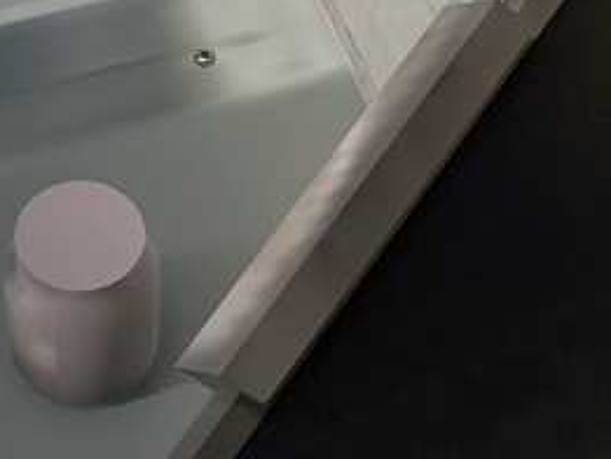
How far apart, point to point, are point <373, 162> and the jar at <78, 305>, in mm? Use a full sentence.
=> As the crow flies, point <373, 162> to the jar at <78, 305> is 377mm.
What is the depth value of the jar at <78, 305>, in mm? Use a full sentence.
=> Relative to the camera, the jar at <78, 305> sits at a depth of 707mm.
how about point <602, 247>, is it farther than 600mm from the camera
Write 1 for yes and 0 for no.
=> 0
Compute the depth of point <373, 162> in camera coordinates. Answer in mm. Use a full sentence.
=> Point <373, 162> appears at a camera distance of 345mm.
